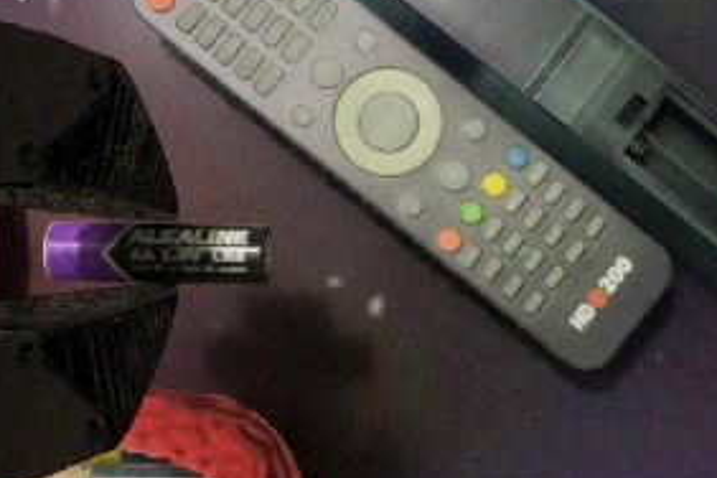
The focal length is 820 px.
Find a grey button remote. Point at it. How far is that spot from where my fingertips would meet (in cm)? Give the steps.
Where the fingertips would meet: pixel (159, 253), depth ≈ 19.8 cm
Grey button remote: pixel (522, 230), depth ≈ 25.5 cm
Ahead = object depth − fingertip depth = 25.5 − 19.8 = 5.7 cm
Right of the fingertips ≈ 9.2 cm
Down from the fingertips ≈ -0.8 cm
Straight-line distance = √(ahead² + right² + down²) = √(5.7² + 9.2² + (-0.8)²) = 10.9 cm
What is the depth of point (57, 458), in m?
0.135
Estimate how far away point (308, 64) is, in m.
0.253
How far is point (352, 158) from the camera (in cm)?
25.2
